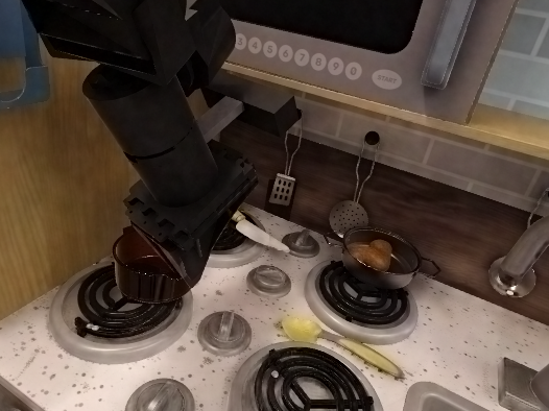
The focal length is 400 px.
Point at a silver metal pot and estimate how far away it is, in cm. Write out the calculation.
Pixel: (408, 261)
Edges: (326, 231), (415, 275)
Size in pixels = √((415 − 326)² + (275 − 231)²) = 99 px
Physical size ≈ 11.7 cm
Distance from the camera = focal length × physical size ÷ size in pixels = 400 × 11.7 ÷ 99 = 47.3 cm
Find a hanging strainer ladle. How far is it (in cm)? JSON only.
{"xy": [340, 208], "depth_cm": 55.0}
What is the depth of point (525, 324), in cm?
48.2
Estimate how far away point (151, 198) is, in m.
0.32
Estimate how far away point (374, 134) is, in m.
0.48
